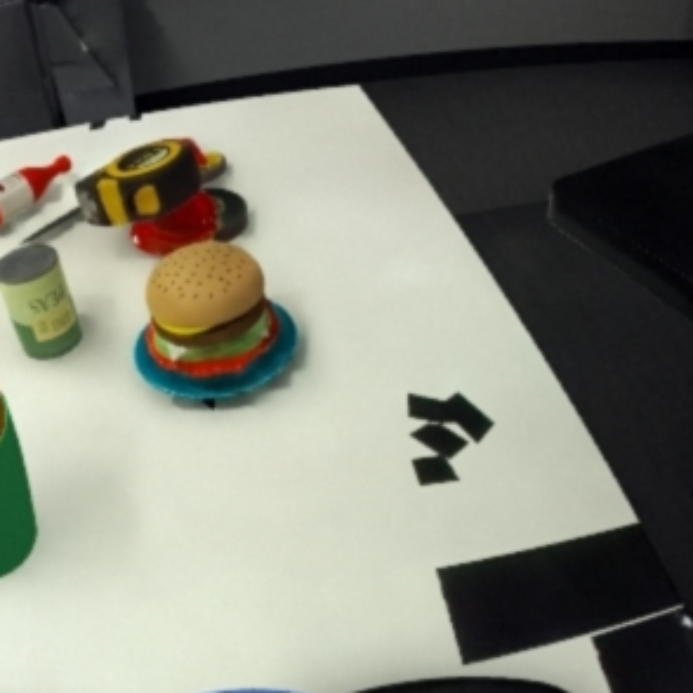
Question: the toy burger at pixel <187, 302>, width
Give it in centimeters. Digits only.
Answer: 6.5

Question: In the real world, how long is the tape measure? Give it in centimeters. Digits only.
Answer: 9.4

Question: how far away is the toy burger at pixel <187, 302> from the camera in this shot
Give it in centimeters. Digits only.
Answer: 38.1

